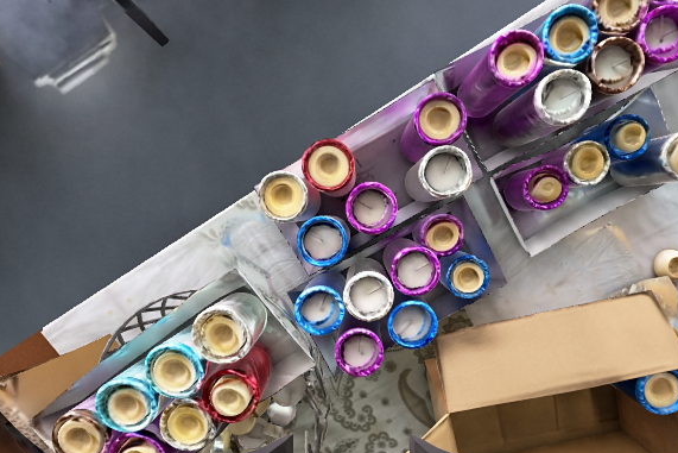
**Tell me the distance between the camera and the tall silver candle at pixel (561,96). Answer in cm. Return JSON.**
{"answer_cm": 32.0}

**What's the lateral misalignment of the small purple candle at pixel (532,186) relative to the jaws? Answer in cm. Return JSON. Count right as positive.**
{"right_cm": 20.3}

**What left-right and up-down translation of the end effector aligns it with the tall purple candle at pixel (496,86), leaving depth alone? Answer in cm. Return JSON. Use signs: + is right and down.**
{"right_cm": 14.0, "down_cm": -26.1}

**is the silver candle at pixel (455,168) on the gripper's right side
Return JSON.**
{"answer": true}

**Is the spot at (540,426) sitting left or right of the fingertips? Return JSON.**
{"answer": "right"}

**How far laterally do the gripper fingers have to travel to be aligned with the tall silver candle at pixel (561,96)? Answer in cm. Return JSON. Positive means right.**
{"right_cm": 20.1}

**Which one, up or down in the camera frame, makes the tool point straight at the silver candle at pixel (455,168)? Return JSON.**
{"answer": "up"}

